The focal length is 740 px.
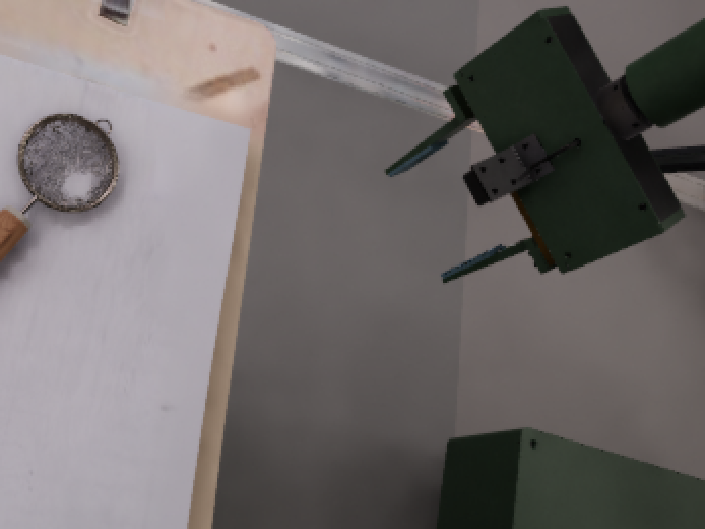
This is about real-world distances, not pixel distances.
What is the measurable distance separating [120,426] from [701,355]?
54.89 inches

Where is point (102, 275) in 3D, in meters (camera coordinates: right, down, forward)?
(-0.172, 0.008, 0.486)

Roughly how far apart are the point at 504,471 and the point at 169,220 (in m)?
0.704

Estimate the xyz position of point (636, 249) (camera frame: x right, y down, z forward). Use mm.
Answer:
(566, -28, 1591)

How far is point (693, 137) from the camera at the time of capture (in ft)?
5.794

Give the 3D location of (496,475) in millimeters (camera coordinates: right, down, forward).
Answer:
(197, 296, 1061)

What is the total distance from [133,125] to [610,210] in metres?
0.329

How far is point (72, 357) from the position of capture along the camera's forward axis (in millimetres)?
462

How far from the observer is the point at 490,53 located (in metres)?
0.500

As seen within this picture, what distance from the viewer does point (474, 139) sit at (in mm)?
1502

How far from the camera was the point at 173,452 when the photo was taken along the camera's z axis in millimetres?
472

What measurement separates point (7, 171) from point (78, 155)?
1.98 inches

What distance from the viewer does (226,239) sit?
533 millimetres

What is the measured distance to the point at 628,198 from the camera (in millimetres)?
475

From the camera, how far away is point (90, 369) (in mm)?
465

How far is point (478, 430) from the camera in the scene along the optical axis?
1.306 metres

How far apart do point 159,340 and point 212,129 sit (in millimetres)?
170
